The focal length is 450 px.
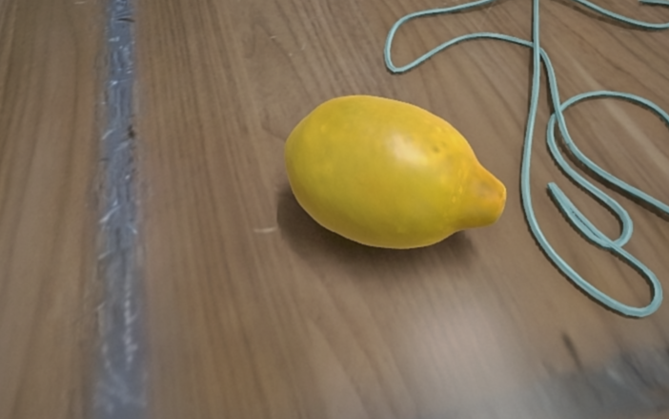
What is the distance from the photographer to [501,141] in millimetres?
219

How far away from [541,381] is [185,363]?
12.9 cm

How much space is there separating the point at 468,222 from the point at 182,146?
0.152 metres

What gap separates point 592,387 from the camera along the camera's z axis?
155mm

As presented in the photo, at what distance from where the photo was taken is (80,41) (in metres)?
0.298

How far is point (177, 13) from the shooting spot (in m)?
0.307

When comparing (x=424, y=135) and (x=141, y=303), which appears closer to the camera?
(x=424, y=135)

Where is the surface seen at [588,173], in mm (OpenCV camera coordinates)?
(115, -16, 205)

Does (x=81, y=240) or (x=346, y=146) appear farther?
(x=81, y=240)

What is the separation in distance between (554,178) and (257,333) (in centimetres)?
14.6

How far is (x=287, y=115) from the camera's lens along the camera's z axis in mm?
242

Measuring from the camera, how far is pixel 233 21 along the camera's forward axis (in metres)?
0.296

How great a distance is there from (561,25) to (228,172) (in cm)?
21.1

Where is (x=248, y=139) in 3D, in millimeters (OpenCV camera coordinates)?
(-45, -36, 234)

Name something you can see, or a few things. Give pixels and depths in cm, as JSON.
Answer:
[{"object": "loose yarn", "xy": [594, 235], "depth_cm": 18.4}, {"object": "yellow lemon", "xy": [425, 170], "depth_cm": 14.9}]

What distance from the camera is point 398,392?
15.9 centimetres

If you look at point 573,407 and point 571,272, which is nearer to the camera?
point 573,407

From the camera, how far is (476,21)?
0.275 meters
